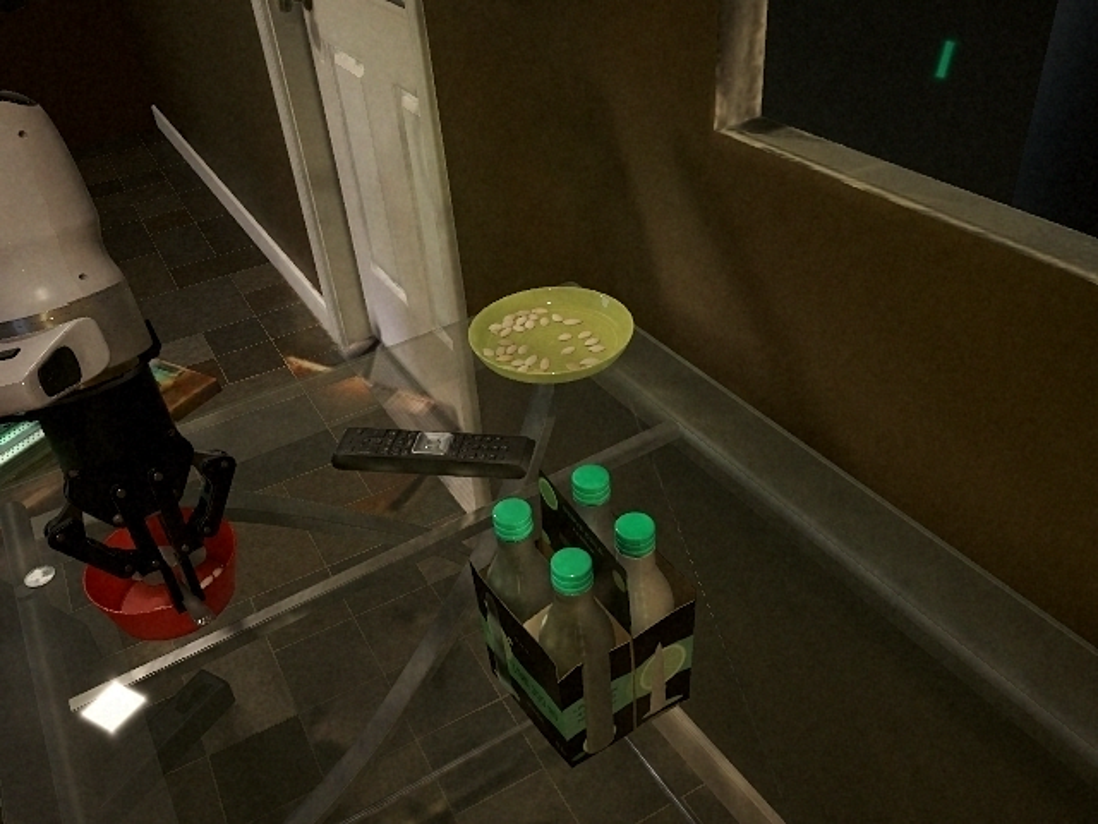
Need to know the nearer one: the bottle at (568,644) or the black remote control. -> The closer one is the bottle.
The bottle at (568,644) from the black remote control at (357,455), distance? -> Estimated: 381 mm.
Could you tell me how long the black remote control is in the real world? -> around 189 mm
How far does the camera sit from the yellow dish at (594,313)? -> I'd estimate 1127 mm.
